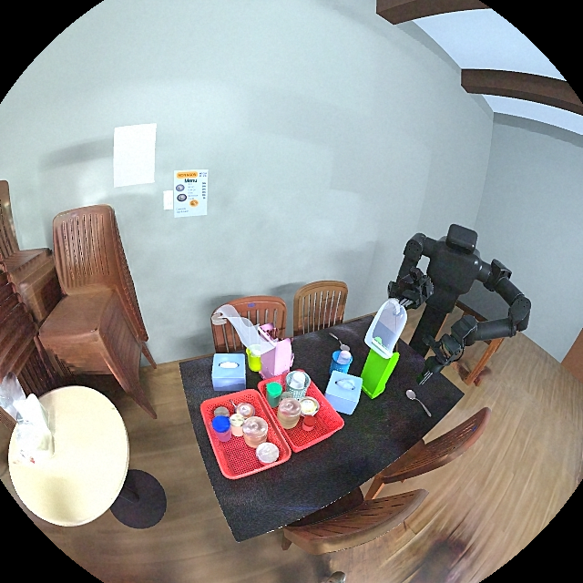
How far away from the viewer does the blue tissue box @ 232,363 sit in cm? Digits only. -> 92.1
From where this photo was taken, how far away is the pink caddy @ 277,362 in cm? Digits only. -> 85.6
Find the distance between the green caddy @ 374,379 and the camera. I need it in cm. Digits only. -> 89.9
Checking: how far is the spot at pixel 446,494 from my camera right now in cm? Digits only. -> 93.9
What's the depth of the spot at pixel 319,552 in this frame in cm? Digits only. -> 29.7
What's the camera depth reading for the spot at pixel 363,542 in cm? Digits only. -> 30.4
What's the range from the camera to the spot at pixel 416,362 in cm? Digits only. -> 114.6
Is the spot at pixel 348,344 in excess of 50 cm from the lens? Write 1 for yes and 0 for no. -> 1
